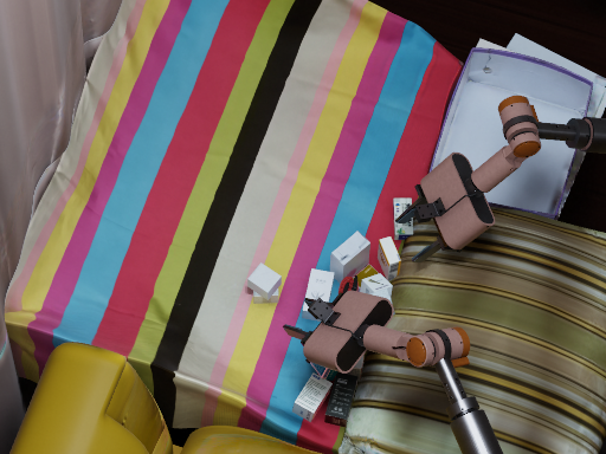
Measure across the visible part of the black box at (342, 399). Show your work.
Actual size ≈ 3.9 cm
Opposite edges: (330, 396), (352, 402)
Apparent size = √((352 − 330)² + (402 − 396)²) = 23 px
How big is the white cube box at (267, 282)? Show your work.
Actual size ≈ 5.2 cm
Opposite edges: (252, 272), (276, 289)
Apparent size = √((276 − 252)² + (289 − 272)²) = 29 px
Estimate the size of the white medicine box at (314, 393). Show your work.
Actual size ≈ 7.3 cm
Opposite edges: (300, 416), (323, 379)
Apparent size = √((323 − 300)² + (416 − 379)²) = 44 px
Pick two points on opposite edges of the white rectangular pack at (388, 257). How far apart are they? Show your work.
Actual size ≈ 7.6 cm
Opposite edges: (380, 238), (396, 276)
Apparent size = √((396 − 380)² + (276 − 238)²) = 41 px
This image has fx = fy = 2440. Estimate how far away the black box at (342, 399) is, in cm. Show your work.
Distance = focal length × actual size ÷ apparent size = 2440 × 3.9 ÷ 23 = 413.7 cm
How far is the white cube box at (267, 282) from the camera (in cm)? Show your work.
Distance = focal length × actual size ÷ apparent size = 2440 × 5.2 ÷ 29 = 437.5 cm
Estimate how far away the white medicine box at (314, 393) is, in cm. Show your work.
Distance = focal length × actual size ÷ apparent size = 2440 × 7.3 ÷ 44 = 404.8 cm
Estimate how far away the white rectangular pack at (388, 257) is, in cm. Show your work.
Distance = focal length × actual size ÷ apparent size = 2440 × 7.6 ÷ 41 = 452.3 cm
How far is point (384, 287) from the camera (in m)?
4.24
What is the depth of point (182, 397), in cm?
413.0
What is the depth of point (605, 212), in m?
4.97
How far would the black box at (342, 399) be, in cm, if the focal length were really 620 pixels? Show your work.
Distance = focal length × actual size ÷ apparent size = 620 × 3.9 ÷ 23 = 105.1 cm
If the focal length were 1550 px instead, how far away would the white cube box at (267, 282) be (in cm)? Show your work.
Distance = focal length × actual size ÷ apparent size = 1550 × 5.2 ÷ 29 = 277.9 cm
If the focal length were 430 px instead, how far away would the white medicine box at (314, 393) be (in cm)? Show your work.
Distance = focal length × actual size ÷ apparent size = 430 × 7.3 ÷ 44 = 71.3 cm
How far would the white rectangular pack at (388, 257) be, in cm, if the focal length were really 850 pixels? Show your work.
Distance = focal length × actual size ÷ apparent size = 850 × 7.6 ÷ 41 = 157.6 cm
